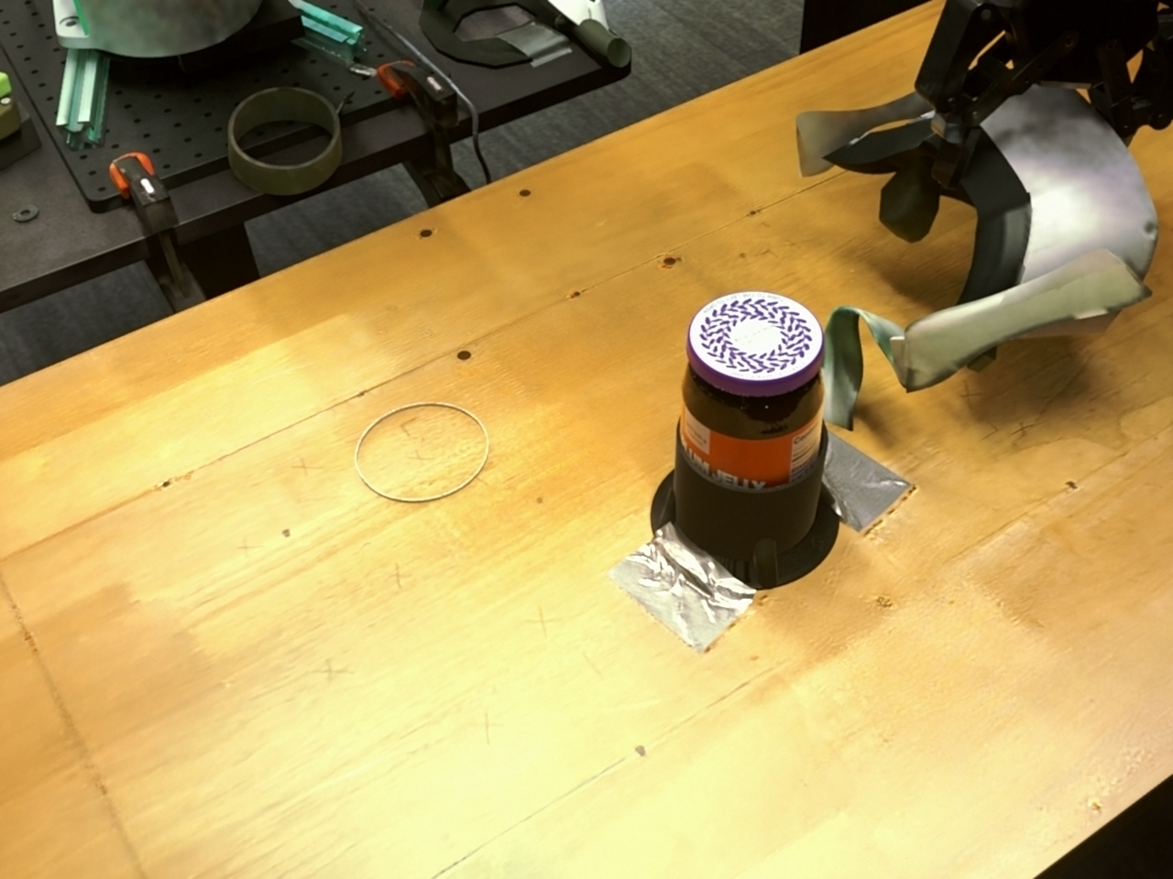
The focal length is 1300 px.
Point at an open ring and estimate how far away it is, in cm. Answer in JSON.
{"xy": [323, 164], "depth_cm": 98.4}
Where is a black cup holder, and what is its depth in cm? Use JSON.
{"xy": [778, 546], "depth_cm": 68.7}
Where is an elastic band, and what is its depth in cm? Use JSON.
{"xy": [431, 500], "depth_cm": 74.3}
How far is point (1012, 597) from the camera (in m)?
0.678
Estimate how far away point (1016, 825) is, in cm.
59.2
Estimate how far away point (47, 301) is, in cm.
224.7
